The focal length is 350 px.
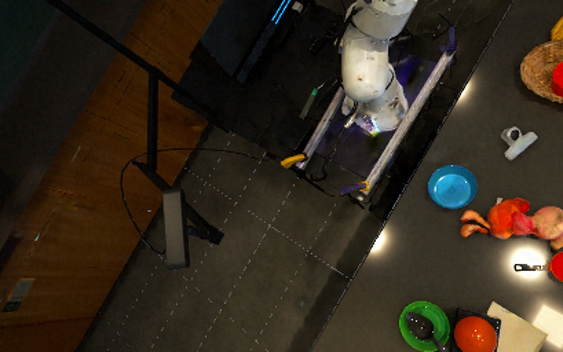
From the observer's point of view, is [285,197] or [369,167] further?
[285,197]

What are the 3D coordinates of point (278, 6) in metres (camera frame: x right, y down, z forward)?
(-0.007, -0.654, 1.397)

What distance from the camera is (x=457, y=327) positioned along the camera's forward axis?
0.768m

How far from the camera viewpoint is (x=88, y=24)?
981mm

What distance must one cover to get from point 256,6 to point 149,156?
0.667 metres

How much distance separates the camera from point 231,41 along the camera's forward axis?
1288 millimetres

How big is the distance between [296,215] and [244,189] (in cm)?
42.6

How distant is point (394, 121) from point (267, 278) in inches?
53.40

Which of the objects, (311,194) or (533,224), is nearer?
(533,224)

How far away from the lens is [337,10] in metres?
2.391

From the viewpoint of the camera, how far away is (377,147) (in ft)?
3.734

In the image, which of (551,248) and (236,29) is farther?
(236,29)

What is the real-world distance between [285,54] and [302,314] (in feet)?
4.507

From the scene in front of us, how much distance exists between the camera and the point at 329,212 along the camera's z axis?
2046mm

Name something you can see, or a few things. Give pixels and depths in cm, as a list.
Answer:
- wicker basket [538,83]: 91.0 cm
- small green bowl [443,332]: 85.8 cm
- blue bowl [463,191]: 92.4 cm
- orange dome [476,344]: 72.5 cm

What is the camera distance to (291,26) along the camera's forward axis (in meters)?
1.416

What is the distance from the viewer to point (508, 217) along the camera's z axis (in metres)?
0.803

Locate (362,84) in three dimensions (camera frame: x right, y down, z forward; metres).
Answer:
(0.184, -0.205, 0.793)
